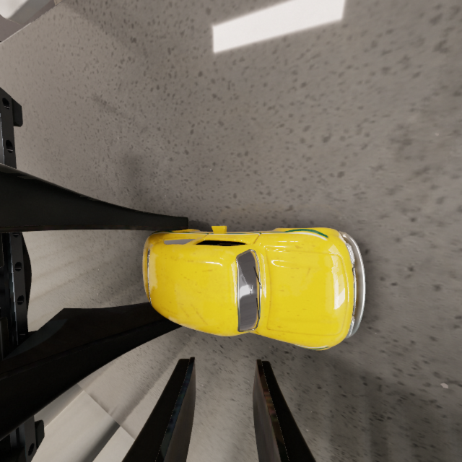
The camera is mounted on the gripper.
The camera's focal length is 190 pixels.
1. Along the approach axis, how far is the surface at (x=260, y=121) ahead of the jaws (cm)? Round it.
3
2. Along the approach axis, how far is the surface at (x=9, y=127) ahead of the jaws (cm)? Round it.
3
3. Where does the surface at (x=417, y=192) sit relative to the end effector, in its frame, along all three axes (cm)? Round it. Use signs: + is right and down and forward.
(7, -8, 1)
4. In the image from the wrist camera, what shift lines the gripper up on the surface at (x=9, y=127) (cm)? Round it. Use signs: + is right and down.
(-9, -10)
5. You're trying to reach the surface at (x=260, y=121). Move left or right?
right
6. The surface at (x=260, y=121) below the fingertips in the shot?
no
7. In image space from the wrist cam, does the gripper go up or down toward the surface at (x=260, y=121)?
up
